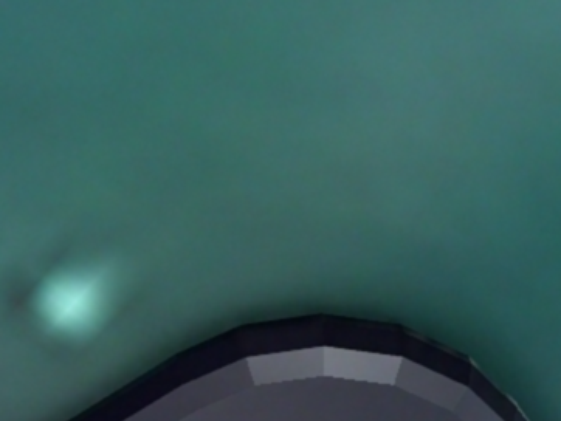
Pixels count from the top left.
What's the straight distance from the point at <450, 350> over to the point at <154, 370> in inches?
0.7 inches
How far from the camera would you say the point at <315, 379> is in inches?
2.2 inches
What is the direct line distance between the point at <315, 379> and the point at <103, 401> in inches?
0.5 inches
